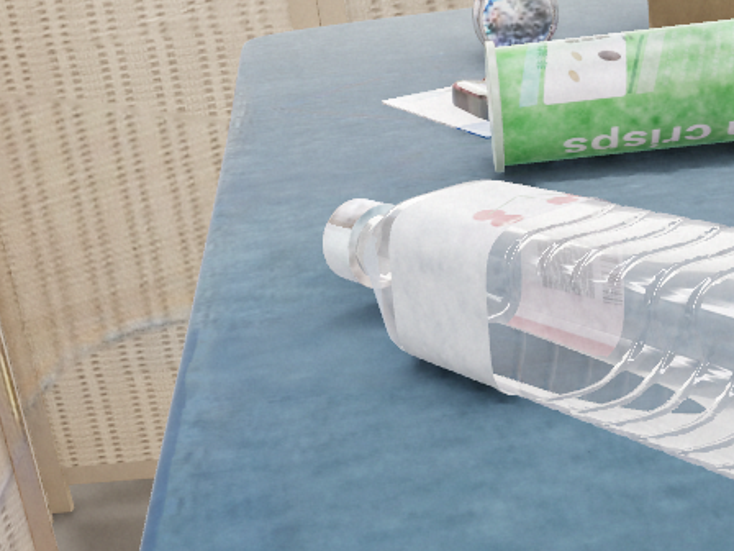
Operator: Compute the depth of the clear plastic bottle at (687,328) in camera coordinates. I need it in m. Answer in JSON.
Robot: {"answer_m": 0.326}
Operator: Roughly how far is the clear plastic bottle at (687,328) from the spot at (300,255) in the actual scene, in m? Answer in JSON.
Robot: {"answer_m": 0.281}
Operator: What is the depth separation between the spot at (308,379) and the spot at (140,292), the farther of the two, in m? Answer in JSON.
Robot: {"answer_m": 1.382}
Operator: If I drew a straight line from the spot at (28,464) to the spot at (416,345), how long would it be, in m? Answer in JSON.
Robot: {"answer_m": 1.016}
